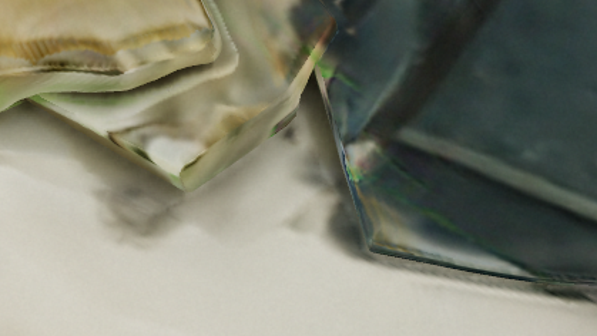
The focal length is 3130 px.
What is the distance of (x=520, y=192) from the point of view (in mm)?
781

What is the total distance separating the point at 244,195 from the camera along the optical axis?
2.595 ft

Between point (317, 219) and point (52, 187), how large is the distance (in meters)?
0.068

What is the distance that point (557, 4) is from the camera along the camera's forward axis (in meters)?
0.788

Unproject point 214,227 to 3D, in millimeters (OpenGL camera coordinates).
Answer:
(-21, -15, -789)

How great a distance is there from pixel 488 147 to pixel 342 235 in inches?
1.68

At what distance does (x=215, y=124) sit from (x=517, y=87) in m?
0.076

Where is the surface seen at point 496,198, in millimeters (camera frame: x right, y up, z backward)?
(49, -8, -781)

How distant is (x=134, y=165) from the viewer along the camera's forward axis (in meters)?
0.796

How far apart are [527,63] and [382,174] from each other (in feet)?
0.151

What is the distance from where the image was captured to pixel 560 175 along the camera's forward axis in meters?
0.778

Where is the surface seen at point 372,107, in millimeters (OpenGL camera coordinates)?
(18, 15, -780)

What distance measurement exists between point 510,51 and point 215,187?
82 millimetres

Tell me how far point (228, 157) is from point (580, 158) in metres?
0.088

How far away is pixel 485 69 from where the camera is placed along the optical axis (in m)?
0.785

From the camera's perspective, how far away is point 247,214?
0.789m

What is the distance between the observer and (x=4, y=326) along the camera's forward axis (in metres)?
0.784

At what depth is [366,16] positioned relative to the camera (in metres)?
0.790
